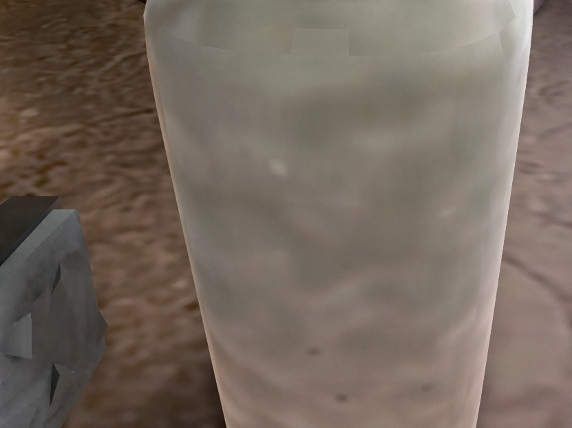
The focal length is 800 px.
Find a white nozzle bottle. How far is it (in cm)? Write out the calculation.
Location: (378, 327)
Opposite edges: (188, 256), (501, 256)
Span in the image = 501 - 188 = 313 px
Actual span ≈ 2.3 cm
Depth = focal length × actual span / span in the image = 800 × 2.3 / 313 = 5.9 cm
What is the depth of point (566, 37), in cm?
15.0
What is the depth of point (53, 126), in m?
0.132
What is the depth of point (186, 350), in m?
0.094
